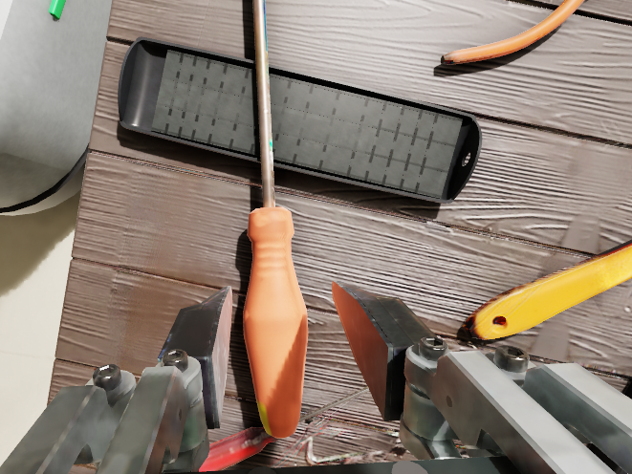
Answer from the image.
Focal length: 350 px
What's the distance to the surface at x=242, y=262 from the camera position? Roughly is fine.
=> Maybe 7 in.
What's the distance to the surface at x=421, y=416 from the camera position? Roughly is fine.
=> Maybe 3 in.
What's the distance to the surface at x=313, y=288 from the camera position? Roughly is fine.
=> Maybe 7 in.
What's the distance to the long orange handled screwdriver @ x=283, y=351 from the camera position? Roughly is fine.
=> Maybe 6 in.
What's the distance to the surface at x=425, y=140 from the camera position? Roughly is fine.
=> Maybe 7 in.
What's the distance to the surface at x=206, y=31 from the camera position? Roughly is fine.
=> Maybe 7 in.
